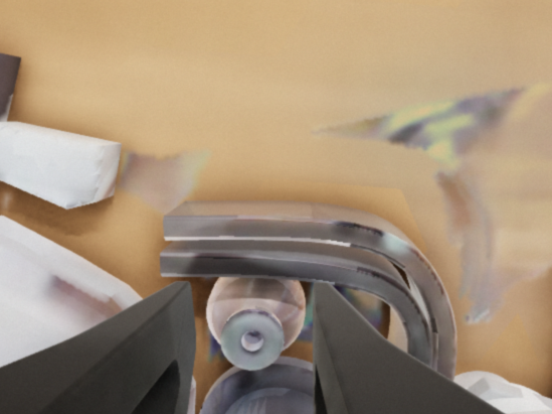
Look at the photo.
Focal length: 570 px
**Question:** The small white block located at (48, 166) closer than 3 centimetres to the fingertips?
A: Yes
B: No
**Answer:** B

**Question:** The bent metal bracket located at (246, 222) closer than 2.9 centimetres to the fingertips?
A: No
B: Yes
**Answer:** B

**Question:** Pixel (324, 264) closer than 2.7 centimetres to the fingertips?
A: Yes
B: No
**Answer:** A

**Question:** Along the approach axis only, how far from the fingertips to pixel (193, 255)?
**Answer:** 0.8 centimetres

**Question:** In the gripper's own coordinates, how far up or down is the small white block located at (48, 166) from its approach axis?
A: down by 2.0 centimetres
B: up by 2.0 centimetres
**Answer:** B

